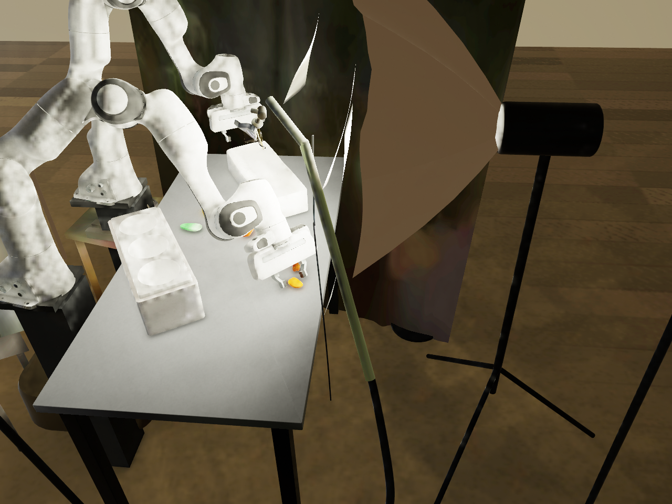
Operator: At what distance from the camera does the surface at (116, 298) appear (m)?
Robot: About 1.53 meters.
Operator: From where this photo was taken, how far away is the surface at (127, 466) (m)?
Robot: About 1.95 meters.
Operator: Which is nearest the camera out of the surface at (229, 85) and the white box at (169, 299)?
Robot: The white box at (169, 299).
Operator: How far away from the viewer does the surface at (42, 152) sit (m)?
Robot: About 1.33 meters.
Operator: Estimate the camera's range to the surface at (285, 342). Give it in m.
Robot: About 1.39 meters.
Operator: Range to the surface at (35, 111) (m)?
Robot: About 1.31 meters.
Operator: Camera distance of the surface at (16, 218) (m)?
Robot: About 1.33 meters.
